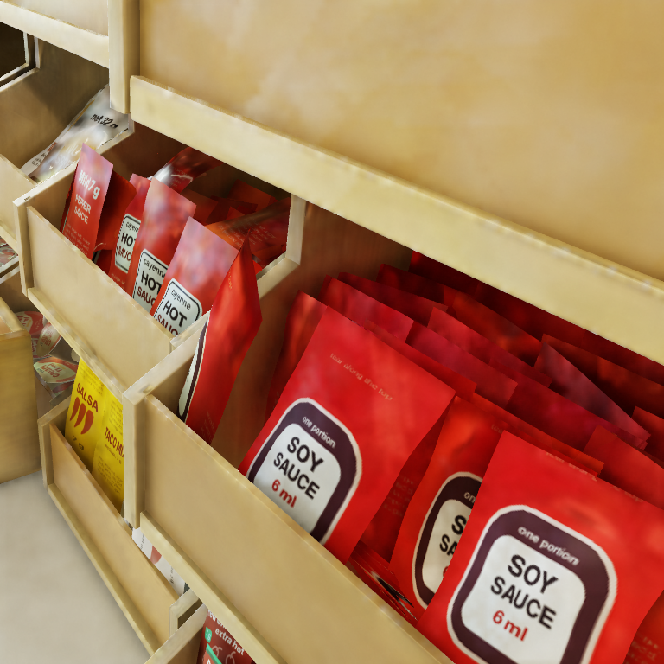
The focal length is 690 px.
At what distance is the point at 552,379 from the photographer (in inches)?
7.77

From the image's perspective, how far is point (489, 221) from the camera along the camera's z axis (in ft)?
0.32

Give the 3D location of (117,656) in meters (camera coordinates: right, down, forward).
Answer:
(-0.102, 0.154, 0.328)

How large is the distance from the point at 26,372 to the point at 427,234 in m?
0.35

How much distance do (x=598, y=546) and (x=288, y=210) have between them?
0.21 m

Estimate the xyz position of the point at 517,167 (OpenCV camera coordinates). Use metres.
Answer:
(0.026, -0.023, 0.096)

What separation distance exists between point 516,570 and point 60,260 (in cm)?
24.4

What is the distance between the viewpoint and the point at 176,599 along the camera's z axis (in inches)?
11.79

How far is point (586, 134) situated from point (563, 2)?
1.6 cm

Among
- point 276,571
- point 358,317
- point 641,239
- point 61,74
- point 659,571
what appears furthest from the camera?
point 61,74

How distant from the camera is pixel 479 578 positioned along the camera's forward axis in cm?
15.4

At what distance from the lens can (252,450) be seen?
19.6cm

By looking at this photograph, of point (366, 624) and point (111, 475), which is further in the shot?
point (111, 475)

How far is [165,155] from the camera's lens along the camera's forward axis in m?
0.37

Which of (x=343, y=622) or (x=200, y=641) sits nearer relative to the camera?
(x=343, y=622)

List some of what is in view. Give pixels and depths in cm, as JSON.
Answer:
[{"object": "soy sauce sachet", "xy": [338, 402], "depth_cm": 18.0}]

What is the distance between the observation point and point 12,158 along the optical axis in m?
0.48

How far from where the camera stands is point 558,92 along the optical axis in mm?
89
